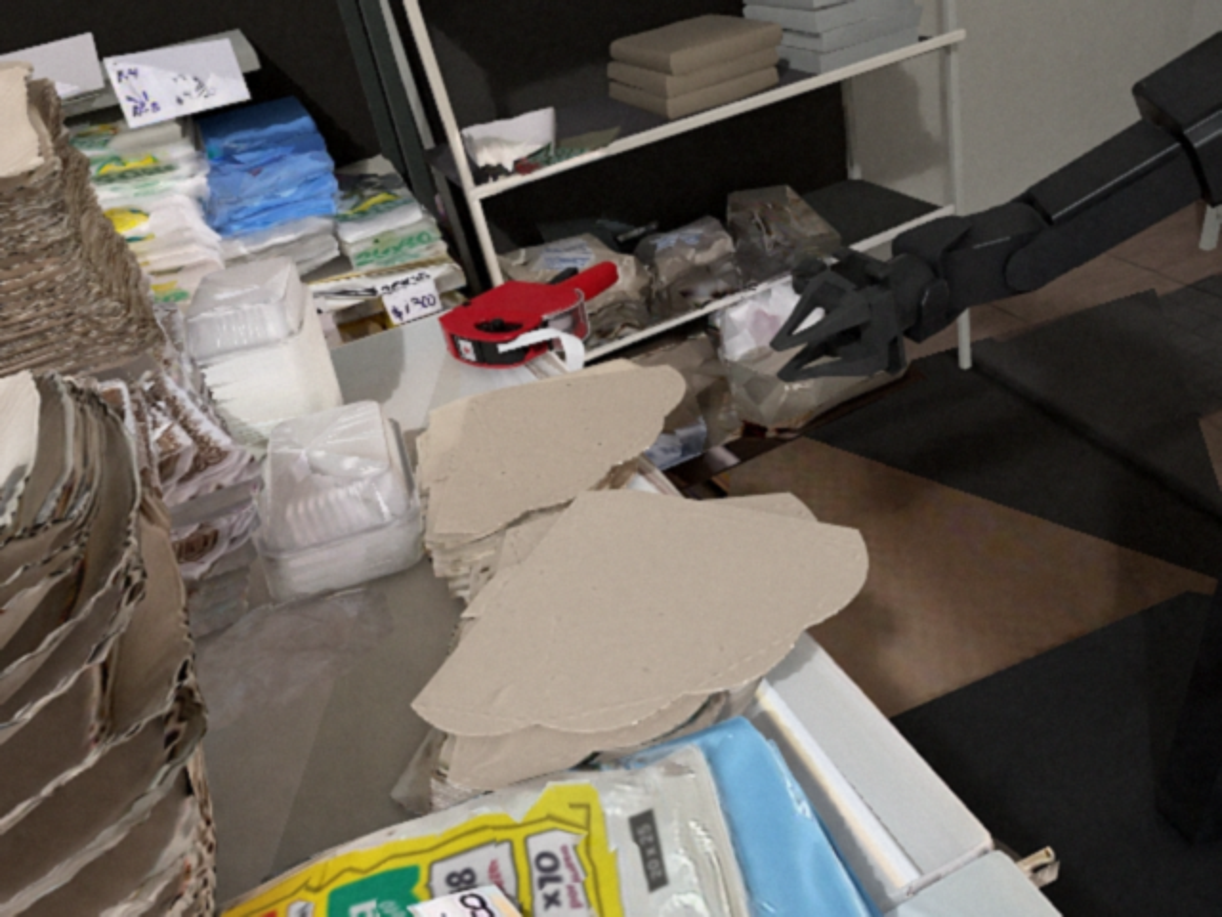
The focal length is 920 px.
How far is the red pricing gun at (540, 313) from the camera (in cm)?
117.3
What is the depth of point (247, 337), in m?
0.852
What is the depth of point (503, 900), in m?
0.411
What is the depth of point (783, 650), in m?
0.518
